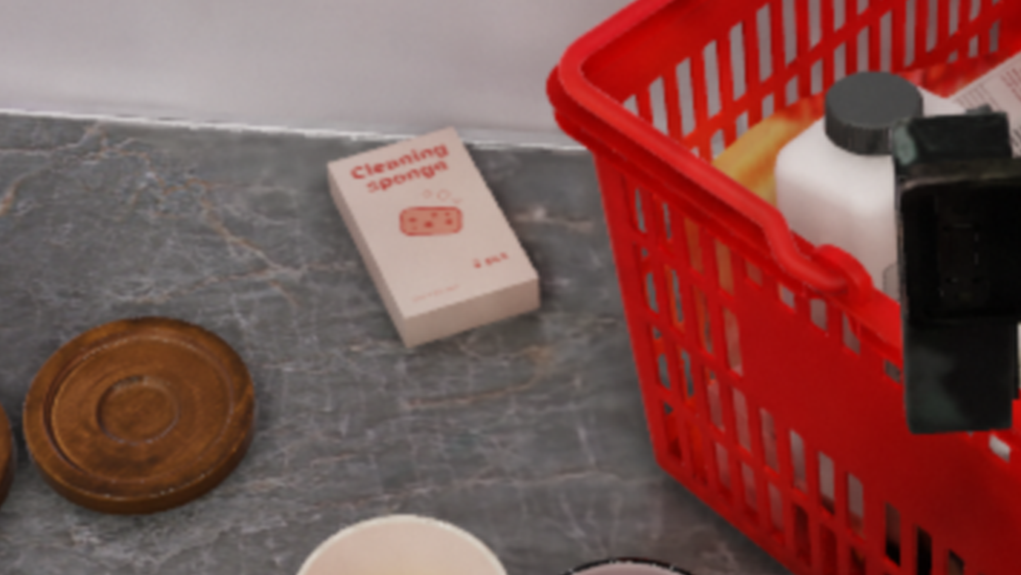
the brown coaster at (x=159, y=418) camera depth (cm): 111
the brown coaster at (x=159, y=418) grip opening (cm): 11
